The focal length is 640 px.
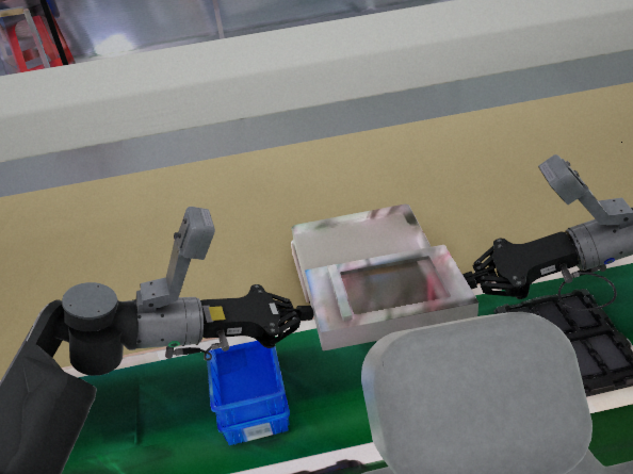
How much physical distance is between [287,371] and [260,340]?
60.4cm

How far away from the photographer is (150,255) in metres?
1.06

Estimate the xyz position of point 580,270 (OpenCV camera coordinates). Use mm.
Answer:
(346, 43, 840)

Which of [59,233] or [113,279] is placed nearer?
[113,279]

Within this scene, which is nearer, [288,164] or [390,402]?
[390,402]

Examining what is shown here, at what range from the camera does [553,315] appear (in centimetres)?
140.0

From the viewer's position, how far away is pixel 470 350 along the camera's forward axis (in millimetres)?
437

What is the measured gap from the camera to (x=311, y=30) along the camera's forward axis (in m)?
0.47

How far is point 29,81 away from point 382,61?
0.805ft

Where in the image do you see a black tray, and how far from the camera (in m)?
[606, 326], 1.357 m

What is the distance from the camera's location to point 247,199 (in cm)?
115.5

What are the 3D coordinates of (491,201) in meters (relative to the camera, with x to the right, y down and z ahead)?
(0.297, -0.060, 1.085)

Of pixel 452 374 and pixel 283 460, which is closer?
pixel 452 374

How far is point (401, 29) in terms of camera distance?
0.45 m

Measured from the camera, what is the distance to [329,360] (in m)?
1.37

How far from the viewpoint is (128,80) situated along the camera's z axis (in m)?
0.43

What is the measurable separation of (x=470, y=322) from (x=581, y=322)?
3.379 feet

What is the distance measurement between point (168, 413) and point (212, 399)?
18.8 cm
